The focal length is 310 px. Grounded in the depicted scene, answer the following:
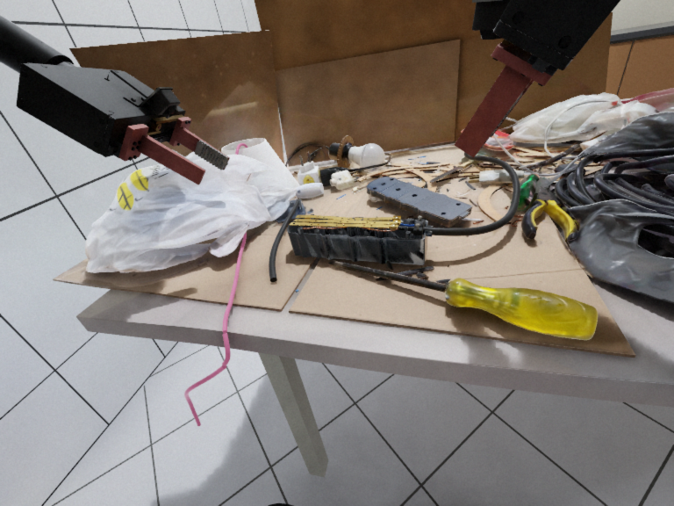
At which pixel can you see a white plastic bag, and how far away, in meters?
(138, 218), 0.417 meters

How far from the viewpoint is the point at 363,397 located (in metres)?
1.060

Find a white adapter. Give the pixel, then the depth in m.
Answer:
(304, 175), 0.574 m

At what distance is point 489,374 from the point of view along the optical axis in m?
0.240

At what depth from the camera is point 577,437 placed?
86.7 cm

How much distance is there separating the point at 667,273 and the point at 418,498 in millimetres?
826

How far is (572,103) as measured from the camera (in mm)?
585

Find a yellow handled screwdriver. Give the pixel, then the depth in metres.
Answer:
(541, 311), 0.233 metres

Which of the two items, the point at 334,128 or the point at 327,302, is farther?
the point at 334,128

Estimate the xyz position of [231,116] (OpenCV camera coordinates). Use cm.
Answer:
(-20.5, -26.4, 59.8)

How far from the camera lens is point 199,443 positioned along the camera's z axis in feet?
3.315

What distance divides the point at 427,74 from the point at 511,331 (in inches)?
24.61

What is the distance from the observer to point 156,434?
105.8 centimetres

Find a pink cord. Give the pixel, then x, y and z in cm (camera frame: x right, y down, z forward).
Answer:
(236,281), at (-11.7, 3.3, 36.0)

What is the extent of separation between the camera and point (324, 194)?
1.876ft

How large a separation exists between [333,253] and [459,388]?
0.899 m

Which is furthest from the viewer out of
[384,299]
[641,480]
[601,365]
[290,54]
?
[641,480]

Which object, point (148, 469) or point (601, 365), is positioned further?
point (148, 469)

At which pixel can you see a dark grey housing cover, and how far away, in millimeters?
(418, 197), 446 millimeters

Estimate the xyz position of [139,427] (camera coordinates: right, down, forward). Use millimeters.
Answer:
(-696, 615, 1089)

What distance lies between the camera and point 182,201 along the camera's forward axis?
42.2cm

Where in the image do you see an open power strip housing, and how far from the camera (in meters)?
(396,242), 0.342 meters

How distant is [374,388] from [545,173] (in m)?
0.866
